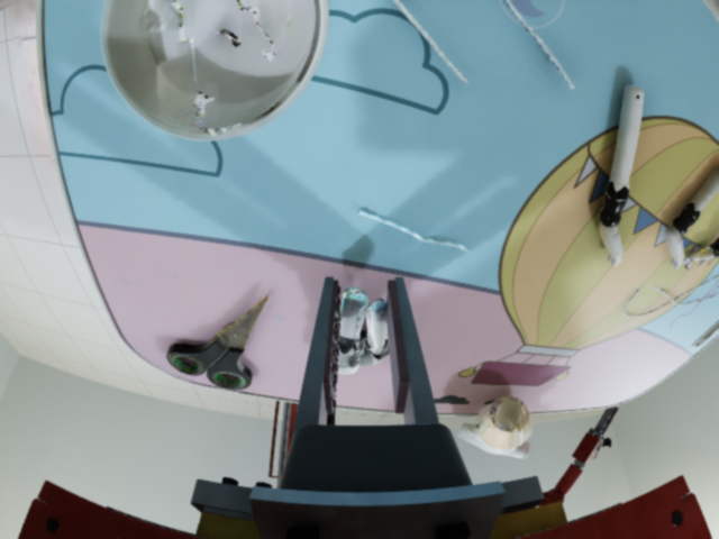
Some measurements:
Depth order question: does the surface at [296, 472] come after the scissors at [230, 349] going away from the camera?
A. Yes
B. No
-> B
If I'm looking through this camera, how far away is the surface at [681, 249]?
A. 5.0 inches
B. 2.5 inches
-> A
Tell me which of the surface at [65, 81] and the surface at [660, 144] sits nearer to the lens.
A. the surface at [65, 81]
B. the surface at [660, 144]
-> A
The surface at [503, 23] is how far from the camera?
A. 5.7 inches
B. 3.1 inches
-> B
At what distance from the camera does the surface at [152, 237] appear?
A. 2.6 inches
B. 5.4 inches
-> B
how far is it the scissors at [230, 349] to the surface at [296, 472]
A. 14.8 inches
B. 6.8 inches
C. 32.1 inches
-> B
